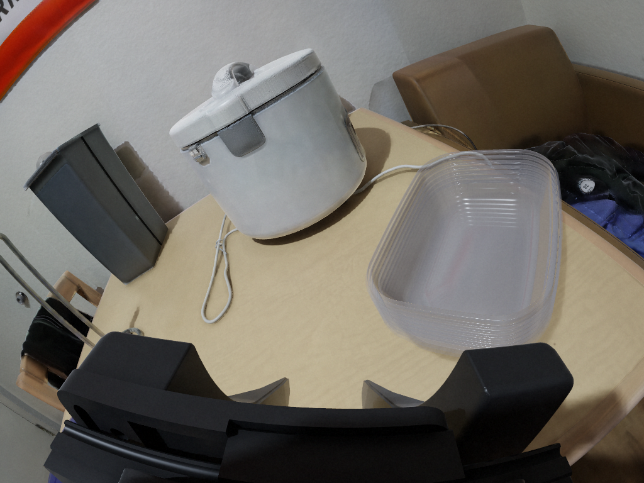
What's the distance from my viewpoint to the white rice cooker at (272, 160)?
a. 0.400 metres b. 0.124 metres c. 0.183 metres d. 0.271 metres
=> a
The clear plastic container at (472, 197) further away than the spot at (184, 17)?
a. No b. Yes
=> a
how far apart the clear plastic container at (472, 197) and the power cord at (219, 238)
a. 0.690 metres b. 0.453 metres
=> b
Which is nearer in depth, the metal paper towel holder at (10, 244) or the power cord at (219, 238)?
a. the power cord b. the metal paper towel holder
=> b
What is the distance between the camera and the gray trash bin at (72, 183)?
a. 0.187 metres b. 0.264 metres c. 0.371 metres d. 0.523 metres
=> d
